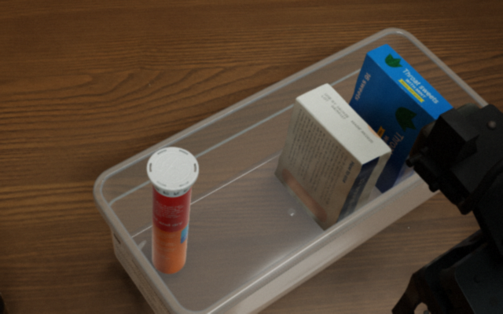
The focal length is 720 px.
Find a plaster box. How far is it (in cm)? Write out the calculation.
Pixel: (322, 143)
Opposite edges: (290, 118), (367, 200)
Size in the image = √((367 − 290)² + (200 − 118)²) = 112 px
True size ≈ 9.5 cm
Distance = focal length × true size ÷ size in the image = 720 × 9.5 ÷ 112 = 61.1 cm
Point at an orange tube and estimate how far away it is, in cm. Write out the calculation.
Pixel: (173, 259)
Opposite edges: (152, 229), (187, 229)
Size in the image = 187 − 152 = 35 px
True size ≈ 2.6 cm
Distance = focal length × true size ÷ size in the image = 720 × 2.6 ÷ 35 = 53.5 cm
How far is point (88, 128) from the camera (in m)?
0.660
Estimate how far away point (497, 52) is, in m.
0.777
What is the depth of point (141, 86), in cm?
69.5
